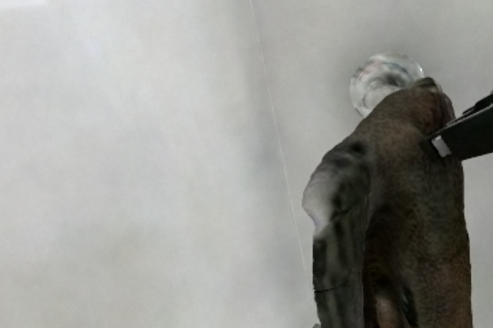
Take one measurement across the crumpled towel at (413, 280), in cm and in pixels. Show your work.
True size ≈ 14.5 cm
Edge pixels: (312, 289), (470, 275)
Apparent size = √((470 - 312)² + (289 - 275)²) = 159 px
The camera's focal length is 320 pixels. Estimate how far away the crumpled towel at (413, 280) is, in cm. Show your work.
Distance from the camera = focal length × true size / apparent size = 320 × 14.5 / 159 = 29.2 cm
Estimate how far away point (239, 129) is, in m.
0.952
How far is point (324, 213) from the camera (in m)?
0.250
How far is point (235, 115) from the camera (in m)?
0.932
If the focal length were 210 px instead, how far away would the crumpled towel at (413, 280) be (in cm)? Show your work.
Distance from the camera = focal length × true size / apparent size = 210 × 14.5 / 159 = 19.2 cm
